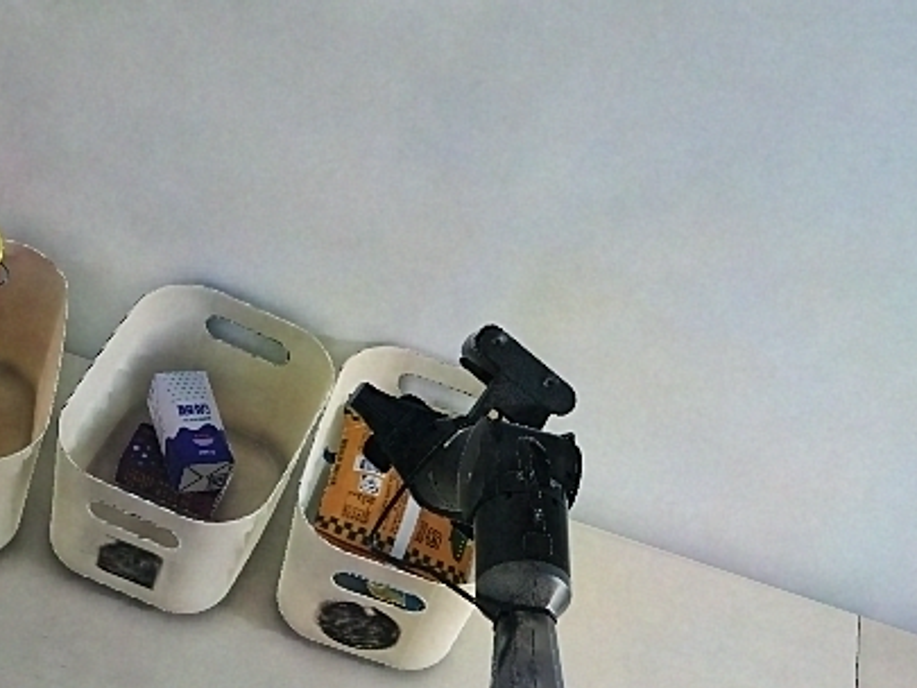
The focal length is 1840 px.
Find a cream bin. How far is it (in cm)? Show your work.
Location: (182, 575)
Endpoints: (108, 585), (242, 301)
Apparent size = √((242 - 108)² + (585 - 301)²) = 314 px
Physical size ≈ 27.1 cm
Distance = focal length · physical size / apparent size = 1840 · 27.1 / 314 = 158.8 cm
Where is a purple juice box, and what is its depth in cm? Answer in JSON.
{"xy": [132, 471], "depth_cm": 156.9}
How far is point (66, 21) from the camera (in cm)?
139.9
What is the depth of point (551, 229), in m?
1.487
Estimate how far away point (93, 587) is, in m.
1.516
